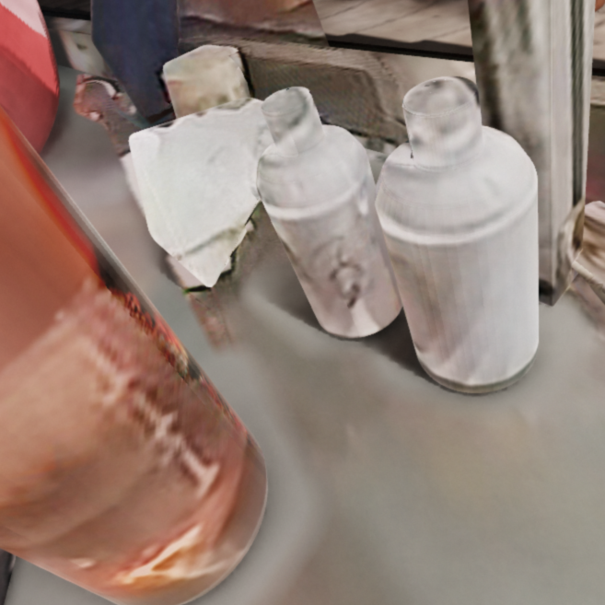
How far back from the lens is the white wrapper at (189, 151)? Answer: 12.5 inches, roughly.
From this vantage point, how far off is the white bottle at (443, 218)? Answer: Around 5.8 inches.
Depth check: is the surface at (356, 40) in front of the surface at (356, 218) from the camera's point of view? Answer: No.
How much extra depth does the surface at (417, 265) have over the surface at (87, 345)? Answer: Close to 1.6 inches.
Checking: how far is the surface at (578, 262) from my camera right now? Answer: The surface at (578, 262) sits about 8.7 inches away.
Hey, which is nearer the camera, the surface at (179, 143) or the surface at (385, 227)? Answer: The surface at (385, 227) is nearer the lens.
Straight-line distance, the white wrapper at (189, 151) to the surface at (417, 265)? Answer: approx 8.0 inches
